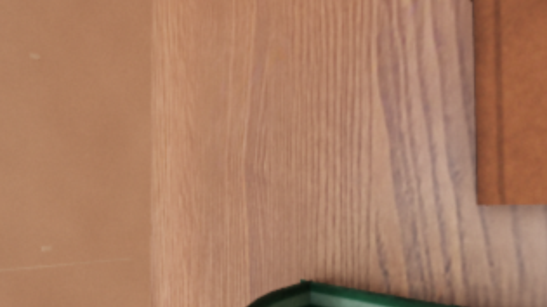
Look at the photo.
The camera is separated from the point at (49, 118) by 30.7 centimetres.
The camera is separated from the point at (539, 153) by 13.3 centimetres.
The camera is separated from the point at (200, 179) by 30.3 centimetres.
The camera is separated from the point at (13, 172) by 28.0 centimetres.
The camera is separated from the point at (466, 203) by 16.2 centimetres.
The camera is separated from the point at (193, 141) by 31.6 centimetres.
